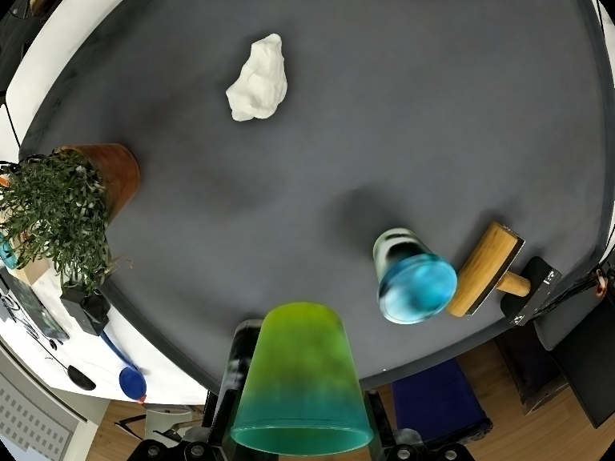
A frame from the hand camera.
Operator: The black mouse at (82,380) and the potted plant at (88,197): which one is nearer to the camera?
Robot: potted plant
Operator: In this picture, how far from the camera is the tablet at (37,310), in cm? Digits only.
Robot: 36.4
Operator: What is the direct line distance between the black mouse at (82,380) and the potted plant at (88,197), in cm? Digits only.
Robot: 85.2
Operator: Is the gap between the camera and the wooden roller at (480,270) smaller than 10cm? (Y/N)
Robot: N
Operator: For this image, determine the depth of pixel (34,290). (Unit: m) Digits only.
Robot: 0.342
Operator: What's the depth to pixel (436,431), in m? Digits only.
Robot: 0.931
